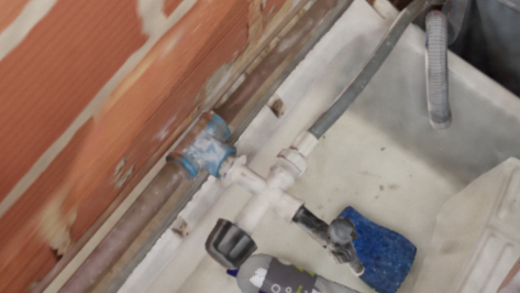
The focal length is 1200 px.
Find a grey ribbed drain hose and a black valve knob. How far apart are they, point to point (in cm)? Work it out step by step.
Grey ribbed drain hose: pixel (441, 112), depth ≈ 140.7 cm
Black valve knob: pixel (230, 241), depth ≈ 117.5 cm
Offset in the image plane ≈ 26.1 cm
Depth offset = 140.7 - 117.5 = 23.2 cm
Straight-line distance = √(offset in the image plane² + depth offset²) = √(26.1² + 23.2²) = 34.9 cm
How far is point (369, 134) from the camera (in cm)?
160.9
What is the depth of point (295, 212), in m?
1.194
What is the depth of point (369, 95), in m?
1.546
